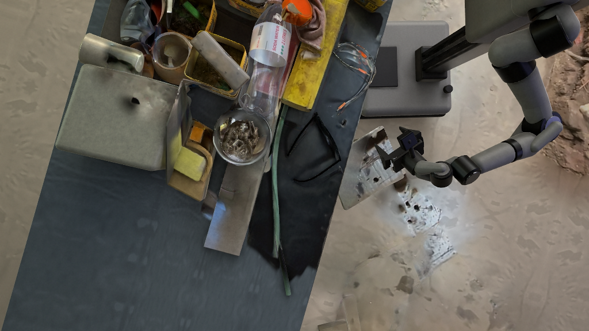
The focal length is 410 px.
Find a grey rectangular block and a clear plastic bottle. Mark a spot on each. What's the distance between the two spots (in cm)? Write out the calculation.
Grey rectangular block: pixel (218, 61), depth: about 102.2 cm
Clear plastic bottle: pixel (266, 85), depth: about 109.3 cm
Difference across the image: about 12.5 cm
Depth difference = 109.3 - 102.2 = 7.1 cm
Total distance = sqrt(difference across the image^2 + depth difference^2) = sqrt(12.5^2 + 7.1^2) = 14.4 cm
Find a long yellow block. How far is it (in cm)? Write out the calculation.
Position in the image: (308, 73)
Opposite edges: (300, 46), (330, 57)
Size in pixels = sqrt((330 - 300)^2 + (57 - 46)^2) = 32 px
True size: about 9.3 cm
Depth = focal length * true size / size in pixels = 410 * 9.3 / 32 = 119.2 cm
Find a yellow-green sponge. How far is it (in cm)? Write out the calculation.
Position in the image: (183, 161)
Opposite edges: (177, 156), (203, 171)
Size in pixels = sqrt((203 - 177)^2 + (171 - 156)^2) = 30 px
True size: about 8.2 cm
Depth = focal length * true size / size in pixels = 410 * 8.2 / 30 = 112.1 cm
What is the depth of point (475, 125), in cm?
228.1
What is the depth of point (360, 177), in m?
1.64
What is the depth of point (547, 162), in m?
2.31
